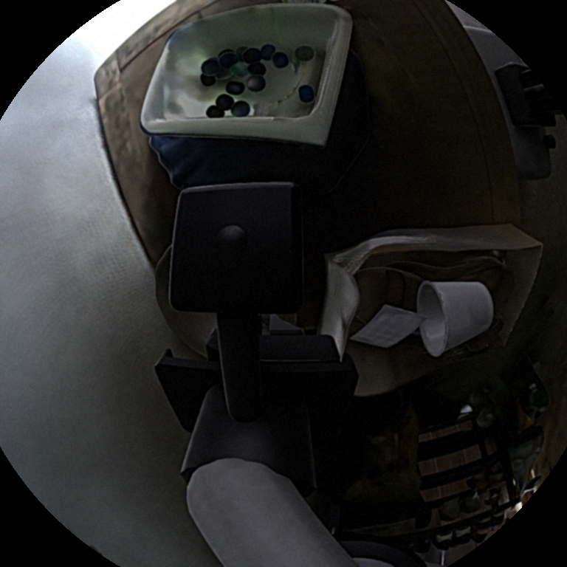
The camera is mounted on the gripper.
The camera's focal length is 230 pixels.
What distance is there between the translucent white plastic cup seen at 457,311 and the surface at 206,254? Measure in cm.
I'd say 22.6cm.
Let me know whether the surface at 526,278 is farther from the camera than 10cm. Yes or no?
Yes.
What distance separates the surface at 517,245 from the camera? Measure in cm.
It's roughly 15.8cm from the lens.
